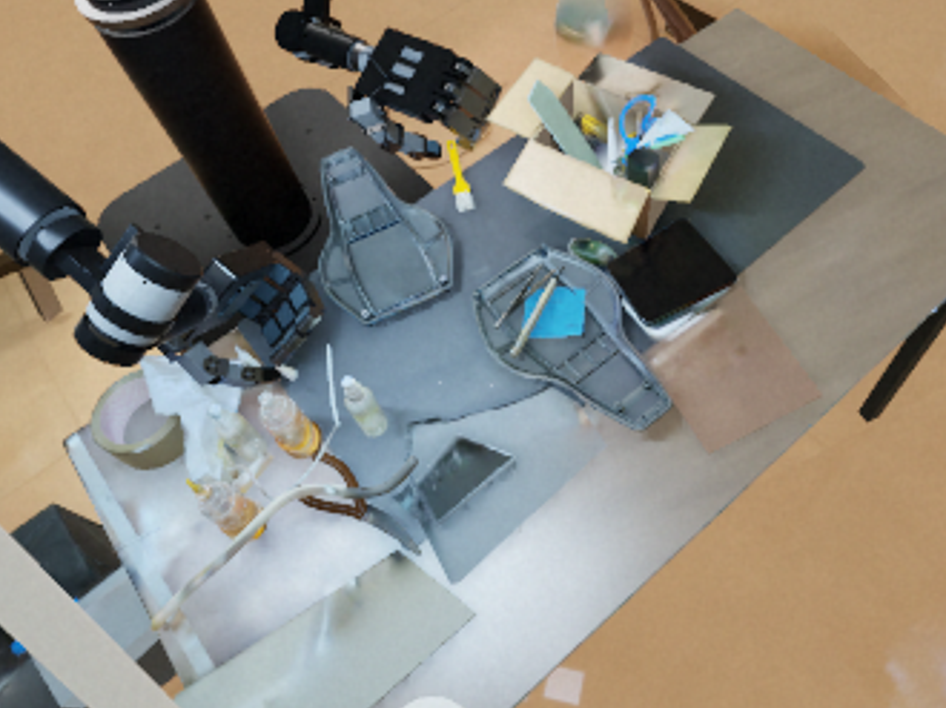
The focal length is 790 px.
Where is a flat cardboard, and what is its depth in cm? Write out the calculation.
Pixel: (738, 351)
Opposite edges: (694, 318), (765, 424)
Apparent span = sqrt((765 - 694)**2 + (424 - 318)**2) = 128 px
Actual span ~ 15.9 cm
Distance = focal length * actual span / apparent span = 790 * 15.9 / 128 = 98.1 cm
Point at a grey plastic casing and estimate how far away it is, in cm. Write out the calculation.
Pixel: (382, 236)
Opposite edges: (330, 236), (450, 236)
Apparent span = 450 - 330 = 120 px
Actual span ~ 17.4 cm
Distance = focal length * actual span / apparent span = 790 * 17.4 / 120 = 114.5 cm
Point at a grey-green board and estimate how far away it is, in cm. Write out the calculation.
Pixel: (293, 677)
Opposite edges: (291, 619), (369, 707)
Apparent span = sqrt((369 - 291)**2 + (707 - 619)**2) = 118 px
Actual span ~ 12.6 cm
Distance = focal length * actual span / apparent span = 790 * 12.6 / 118 = 84.4 cm
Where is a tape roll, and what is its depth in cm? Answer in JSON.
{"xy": [130, 391], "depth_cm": 98.9}
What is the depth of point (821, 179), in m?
1.124
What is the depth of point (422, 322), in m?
1.048
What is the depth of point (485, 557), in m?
0.874
